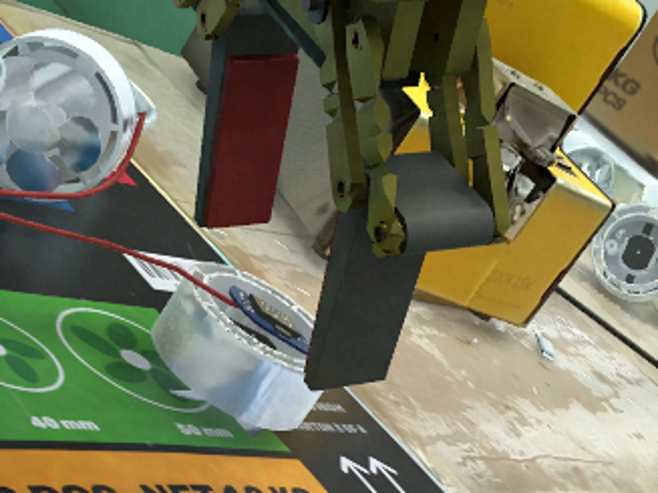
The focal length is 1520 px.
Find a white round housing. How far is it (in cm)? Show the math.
Location: (638, 228)
Opposite edges: (638, 203), (638, 301)
Apparent size = 301 - 203 = 98 px
Actual size ~ 5.7 cm
Distance from the camera = focal length * actual size / apparent size = 1520 * 5.7 / 98 = 88.4 cm
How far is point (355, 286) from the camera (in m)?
0.383
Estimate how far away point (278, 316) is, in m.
0.450
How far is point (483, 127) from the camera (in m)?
0.357
